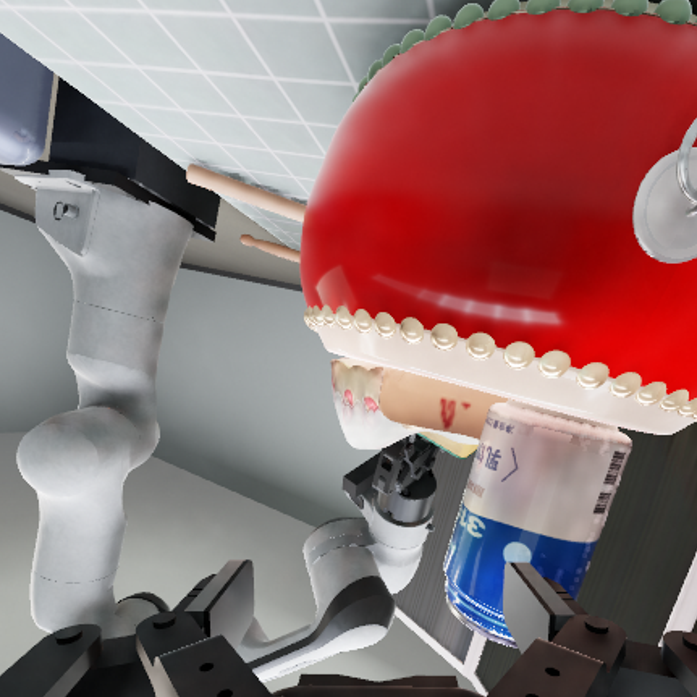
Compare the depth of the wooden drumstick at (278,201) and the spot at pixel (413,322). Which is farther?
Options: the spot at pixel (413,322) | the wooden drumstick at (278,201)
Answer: the wooden drumstick at (278,201)
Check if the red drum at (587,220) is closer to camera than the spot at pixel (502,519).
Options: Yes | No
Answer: Yes
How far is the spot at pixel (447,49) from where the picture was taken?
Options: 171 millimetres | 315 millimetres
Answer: 171 millimetres
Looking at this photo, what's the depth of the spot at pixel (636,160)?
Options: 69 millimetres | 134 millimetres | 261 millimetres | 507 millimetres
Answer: 134 millimetres
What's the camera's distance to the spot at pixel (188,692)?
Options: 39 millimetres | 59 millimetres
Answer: 59 millimetres
